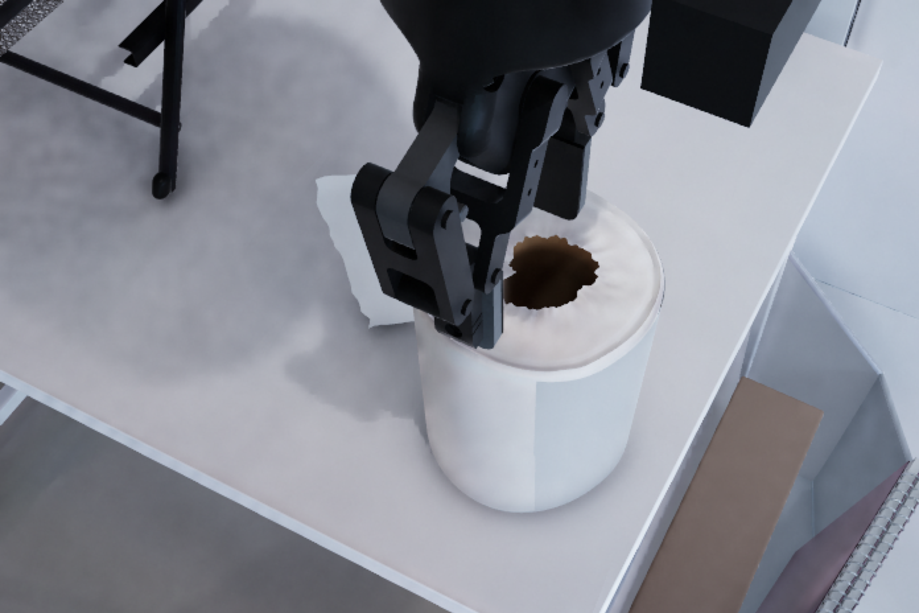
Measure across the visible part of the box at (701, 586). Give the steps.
Physical size ≈ 6.0 cm
Edges: (651, 563), (741, 606)
Size in the image = √((741 - 651)² + (606 - 563)²) = 100 px
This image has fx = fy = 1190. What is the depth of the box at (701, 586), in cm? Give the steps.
Depth = focal length · physical size / size in the image = 1190 · 6.0 / 100 = 71.4 cm
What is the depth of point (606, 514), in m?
0.520
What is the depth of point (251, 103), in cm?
65.2
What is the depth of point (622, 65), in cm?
38.9
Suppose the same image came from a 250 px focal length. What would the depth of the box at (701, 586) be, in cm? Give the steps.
Depth = focal length · physical size / size in the image = 250 · 6.0 / 100 = 15.0 cm
